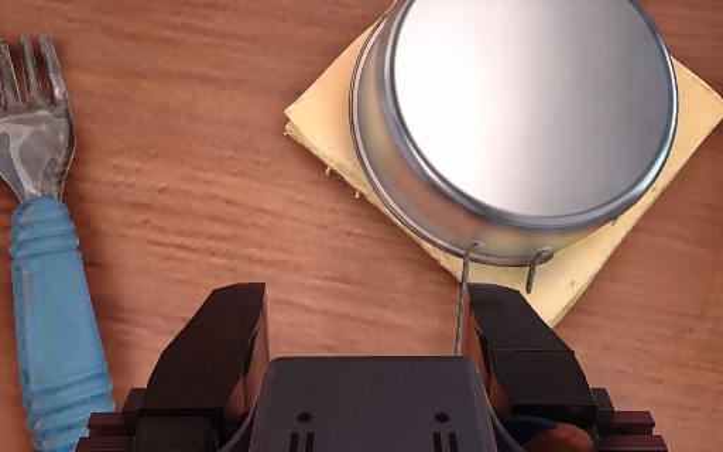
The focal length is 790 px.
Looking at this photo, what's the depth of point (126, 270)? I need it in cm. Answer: 23.4 cm
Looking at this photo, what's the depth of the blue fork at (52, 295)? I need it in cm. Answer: 21.2 cm
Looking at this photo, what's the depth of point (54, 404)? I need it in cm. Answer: 20.8 cm
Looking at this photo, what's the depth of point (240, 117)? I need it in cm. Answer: 24.9 cm
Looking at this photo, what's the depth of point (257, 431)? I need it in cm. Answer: 9.2 cm
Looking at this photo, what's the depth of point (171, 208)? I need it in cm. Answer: 24.0 cm
